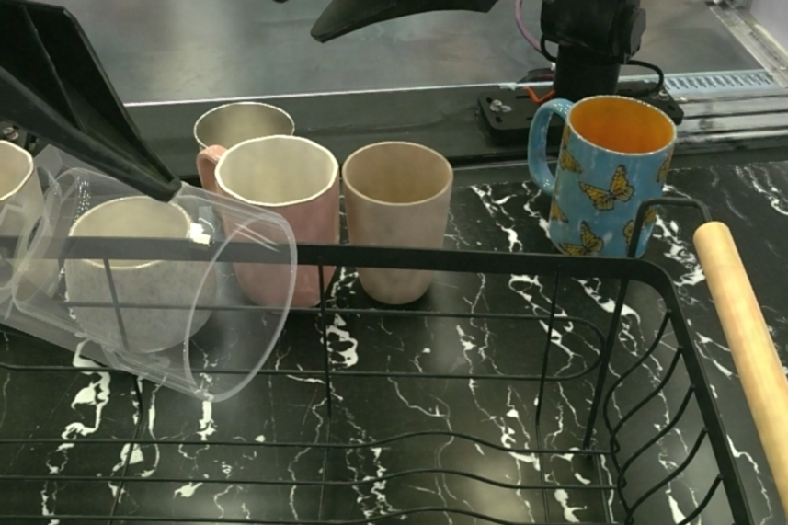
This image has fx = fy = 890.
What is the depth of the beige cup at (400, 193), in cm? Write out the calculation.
Real size ~ 7.4 cm
Edges: (343, 191), (450, 196)
Apparent size = sqrt((450 - 343)**2 + (196 - 191)**2) = 107 px
Depth = focal length * real size / apparent size = 890 * 7.4 / 107 = 61.6 cm
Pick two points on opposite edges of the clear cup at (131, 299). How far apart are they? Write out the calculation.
Real size ~ 6.7 cm
Edges: (110, 366), (164, 201)
Apparent size = sqrt((164 - 110)**2 + (366 - 201)**2) = 174 px
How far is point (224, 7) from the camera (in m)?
1.019
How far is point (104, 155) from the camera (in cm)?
30.3
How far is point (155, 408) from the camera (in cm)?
59.2
